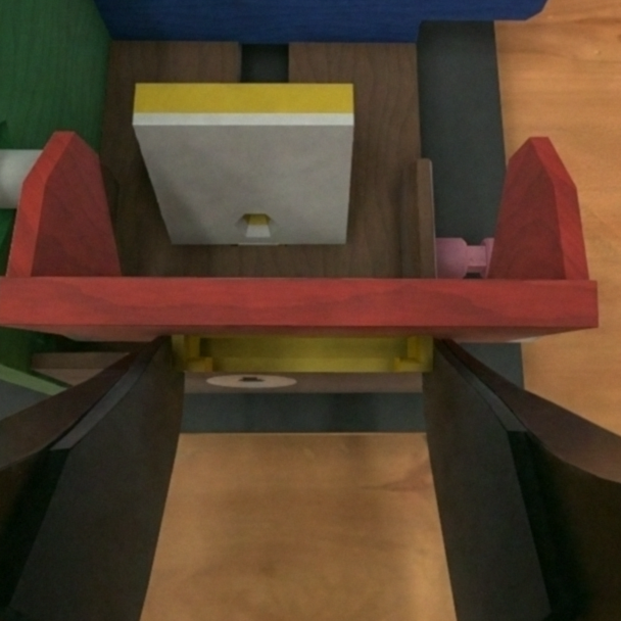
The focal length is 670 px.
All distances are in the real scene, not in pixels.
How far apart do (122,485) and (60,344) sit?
3.14 inches

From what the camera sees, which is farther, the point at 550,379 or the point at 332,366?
the point at 550,379

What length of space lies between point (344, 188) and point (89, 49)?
0.090 meters

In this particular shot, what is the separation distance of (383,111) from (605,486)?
6.49 inches

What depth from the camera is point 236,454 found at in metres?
0.209

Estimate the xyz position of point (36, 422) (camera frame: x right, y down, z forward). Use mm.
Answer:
(-36, 15, 89)

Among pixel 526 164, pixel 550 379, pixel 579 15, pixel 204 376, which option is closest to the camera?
pixel 526 164

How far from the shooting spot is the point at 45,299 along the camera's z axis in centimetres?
11.1

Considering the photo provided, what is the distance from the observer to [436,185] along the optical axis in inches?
8.63

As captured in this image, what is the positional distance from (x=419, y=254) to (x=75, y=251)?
89 millimetres

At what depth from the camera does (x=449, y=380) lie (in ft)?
0.405

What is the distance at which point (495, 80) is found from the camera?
0.750 feet

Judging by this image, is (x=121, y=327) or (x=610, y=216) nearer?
(x=121, y=327)

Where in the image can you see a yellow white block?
(231, 161)

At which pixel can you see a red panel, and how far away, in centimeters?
[237, 324], 11.0 centimeters

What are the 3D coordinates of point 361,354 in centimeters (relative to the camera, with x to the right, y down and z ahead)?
(1.1, 1.0, 14.9)

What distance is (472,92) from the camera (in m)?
0.228

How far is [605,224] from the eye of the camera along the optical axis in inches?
8.92

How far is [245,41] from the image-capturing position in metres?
0.219
